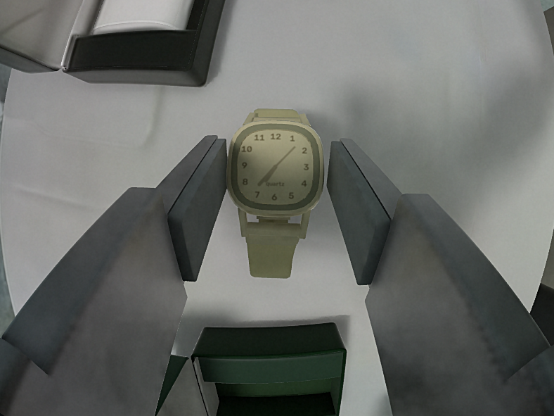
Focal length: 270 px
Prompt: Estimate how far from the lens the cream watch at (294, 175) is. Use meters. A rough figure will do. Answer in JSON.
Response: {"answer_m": 0.09}

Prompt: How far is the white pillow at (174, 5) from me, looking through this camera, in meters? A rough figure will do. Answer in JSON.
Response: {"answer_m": 0.12}

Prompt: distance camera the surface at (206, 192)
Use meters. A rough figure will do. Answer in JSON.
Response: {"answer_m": 0.06}

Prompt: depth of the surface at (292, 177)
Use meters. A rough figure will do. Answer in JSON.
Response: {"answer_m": 0.09}

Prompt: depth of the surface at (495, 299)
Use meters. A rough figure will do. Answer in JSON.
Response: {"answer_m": 0.02}

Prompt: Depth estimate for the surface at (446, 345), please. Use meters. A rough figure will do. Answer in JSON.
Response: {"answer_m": 0.03}

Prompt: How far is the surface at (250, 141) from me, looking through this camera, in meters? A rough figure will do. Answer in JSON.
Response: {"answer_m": 0.09}

